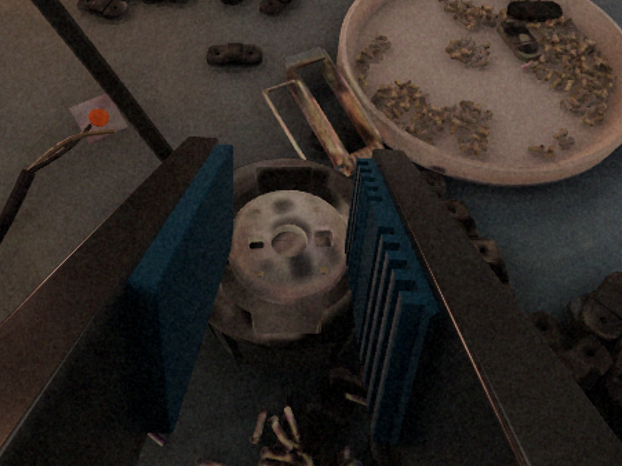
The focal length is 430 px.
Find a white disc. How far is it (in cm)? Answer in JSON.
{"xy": [282, 280], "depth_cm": 8.4}
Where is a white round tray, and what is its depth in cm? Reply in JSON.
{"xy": [421, 28], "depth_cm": 19.1}
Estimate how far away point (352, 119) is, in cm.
16.4
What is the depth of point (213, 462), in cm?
11.4
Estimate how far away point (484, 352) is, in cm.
3.4
